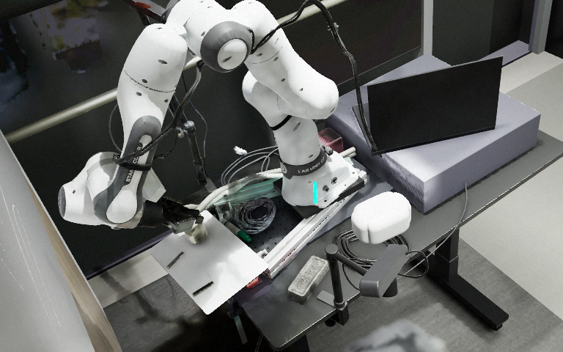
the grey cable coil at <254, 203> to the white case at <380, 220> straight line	1.3 ft.
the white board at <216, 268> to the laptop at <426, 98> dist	2.3 ft.
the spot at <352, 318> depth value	7.9 ft.
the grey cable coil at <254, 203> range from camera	5.6 ft.
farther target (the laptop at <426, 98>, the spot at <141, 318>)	The spot at <141, 318>.
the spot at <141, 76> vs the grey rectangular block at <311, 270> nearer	The spot at <141, 76>.
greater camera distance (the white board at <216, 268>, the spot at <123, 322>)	The spot at <123, 322>.
